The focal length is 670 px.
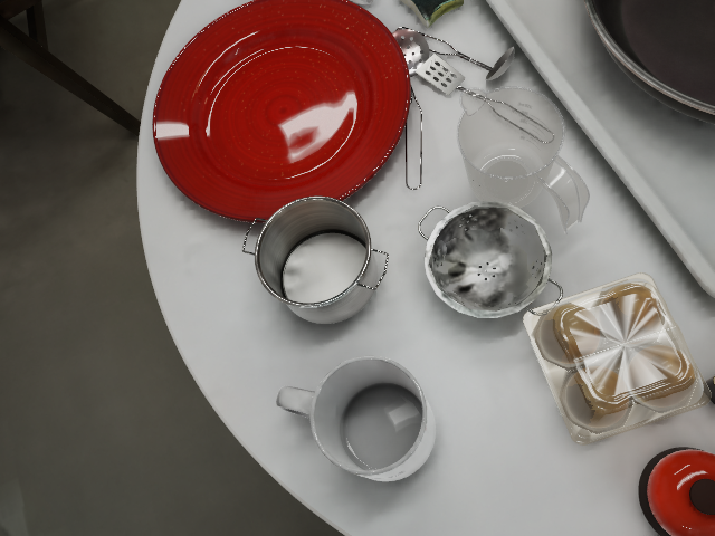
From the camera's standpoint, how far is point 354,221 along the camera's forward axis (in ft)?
1.847

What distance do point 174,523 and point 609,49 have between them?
1.128 m

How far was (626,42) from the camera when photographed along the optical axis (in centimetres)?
61.9

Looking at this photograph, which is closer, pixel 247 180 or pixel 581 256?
pixel 581 256

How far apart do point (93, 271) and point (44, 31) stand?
51.0 centimetres

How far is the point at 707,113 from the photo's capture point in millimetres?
536

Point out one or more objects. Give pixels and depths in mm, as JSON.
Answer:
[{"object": "chair", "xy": [89, 94], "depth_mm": 1427}, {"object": "white mug", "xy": [383, 442], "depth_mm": 536}, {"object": "steel small bowl", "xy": [459, 289], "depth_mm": 563}, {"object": "clear plastic cup", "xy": [494, 137], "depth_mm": 597}, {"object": "steel pot", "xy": [312, 249], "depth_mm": 611}, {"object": "clear egg pack", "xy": [620, 329], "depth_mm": 472}]

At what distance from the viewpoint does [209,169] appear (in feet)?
2.117

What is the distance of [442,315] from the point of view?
1.872 feet

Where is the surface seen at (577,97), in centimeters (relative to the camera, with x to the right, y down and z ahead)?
(19.2, -14.9, 58.5)

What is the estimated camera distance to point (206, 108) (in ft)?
2.236

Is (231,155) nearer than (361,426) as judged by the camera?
No

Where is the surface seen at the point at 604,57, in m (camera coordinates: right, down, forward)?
(0.230, -0.196, 0.622)

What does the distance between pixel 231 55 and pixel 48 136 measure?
1.147 m

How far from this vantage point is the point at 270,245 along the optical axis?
57.2 cm

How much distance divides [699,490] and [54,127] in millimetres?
1627

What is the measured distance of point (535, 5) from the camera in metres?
0.656

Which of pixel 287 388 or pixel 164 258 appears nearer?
pixel 287 388
